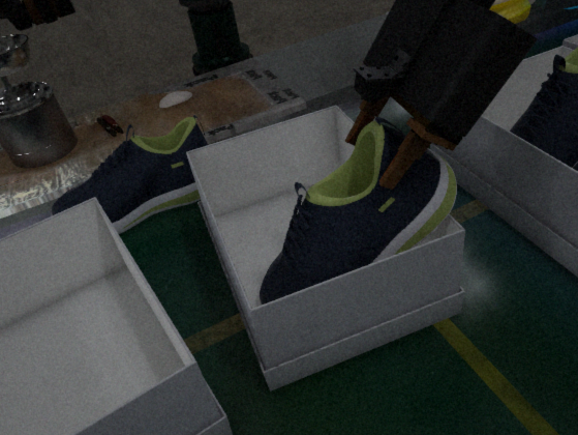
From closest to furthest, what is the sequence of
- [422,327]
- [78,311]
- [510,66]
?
[510,66], [422,327], [78,311]

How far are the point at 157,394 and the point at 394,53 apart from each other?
1.160 feet

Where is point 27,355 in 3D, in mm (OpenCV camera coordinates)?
(-311, 164, 608)

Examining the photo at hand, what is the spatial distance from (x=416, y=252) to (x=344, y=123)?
0.910 feet

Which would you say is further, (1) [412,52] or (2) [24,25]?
(2) [24,25]

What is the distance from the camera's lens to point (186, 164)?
30.06 inches

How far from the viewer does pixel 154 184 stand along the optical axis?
76.6 centimetres

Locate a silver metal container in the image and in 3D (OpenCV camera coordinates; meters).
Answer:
(17, 124), at (-0.450, -0.153, 0.845)

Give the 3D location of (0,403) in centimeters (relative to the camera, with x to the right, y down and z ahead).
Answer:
(-31.7, 20.4, 56.2)

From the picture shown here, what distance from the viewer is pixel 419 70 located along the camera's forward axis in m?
0.42

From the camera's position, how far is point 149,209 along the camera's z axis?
78.0 cm

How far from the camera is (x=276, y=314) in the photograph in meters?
0.47

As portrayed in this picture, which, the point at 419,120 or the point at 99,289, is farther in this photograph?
the point at 99,289

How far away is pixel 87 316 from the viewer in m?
0.64

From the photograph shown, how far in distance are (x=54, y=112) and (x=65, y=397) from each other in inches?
20.72

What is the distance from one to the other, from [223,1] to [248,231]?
0.61 m

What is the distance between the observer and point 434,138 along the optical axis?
41.0 cm

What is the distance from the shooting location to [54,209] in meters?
0.75
